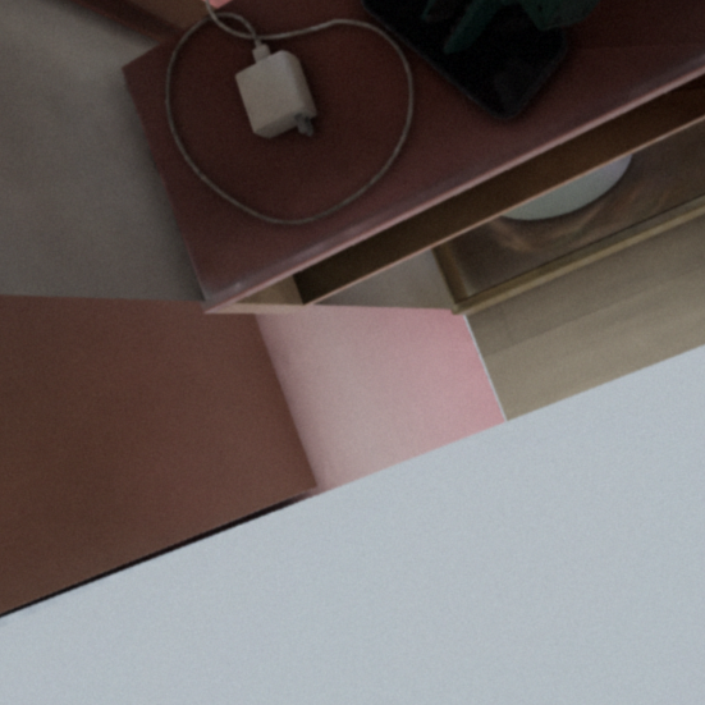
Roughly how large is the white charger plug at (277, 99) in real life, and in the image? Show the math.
True size: about 5.8 cm
Endpoints: (264, 58), (287, 129)
Size in pixels = sqrt((287 - 264)^2 + (129 - 58)^2) = 75 px
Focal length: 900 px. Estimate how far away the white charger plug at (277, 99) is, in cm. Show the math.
Depth = focal length * true size / size in pixels = 900 * 5.8 / 75 = 69.6 cm
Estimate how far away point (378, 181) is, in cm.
72.2
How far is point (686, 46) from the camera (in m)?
0.645
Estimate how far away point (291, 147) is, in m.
0.746
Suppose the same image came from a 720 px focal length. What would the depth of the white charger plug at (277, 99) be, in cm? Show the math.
Depth = focal length * true size / size in pixels = 720 * 5.8 / 75 = 55.7 cm
